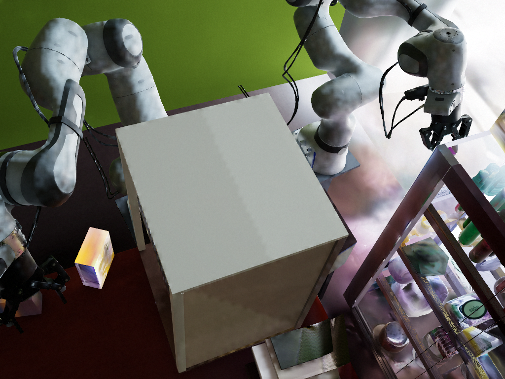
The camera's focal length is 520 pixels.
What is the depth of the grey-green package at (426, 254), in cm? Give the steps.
True span ~ 11.8 cm
Opposite edges: (418, 241), (439, 275)
Span in pixels = sqrt((439 - 418)**2 + (275 - 241)**2) = 40 px
Distance from the camera = focal length * true span / span in pixels = 520 * 11.8 / 40 = 153.4 cm
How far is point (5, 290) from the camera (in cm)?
93.1
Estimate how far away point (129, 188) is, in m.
0.99
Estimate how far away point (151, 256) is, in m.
1.20
